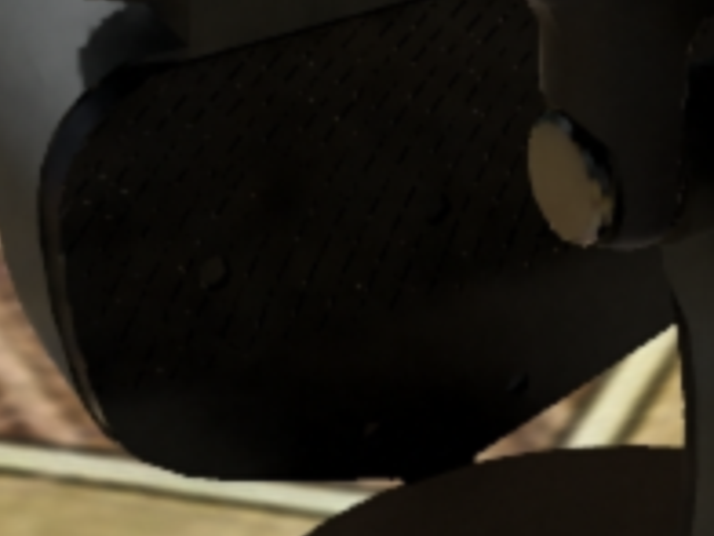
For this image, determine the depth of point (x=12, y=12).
26.9 centimetres from the camera.
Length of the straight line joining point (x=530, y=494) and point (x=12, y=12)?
Close to 5.4 centimetres.
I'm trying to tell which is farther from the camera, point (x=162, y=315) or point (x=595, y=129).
I think point (x=162, y=315).
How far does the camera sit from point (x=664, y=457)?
It's 28.8 centimetres away.
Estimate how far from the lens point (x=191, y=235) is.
About 26.7 centimetres from the camera.
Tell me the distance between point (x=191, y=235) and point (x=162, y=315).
Best guess: 0.6 centimetres.
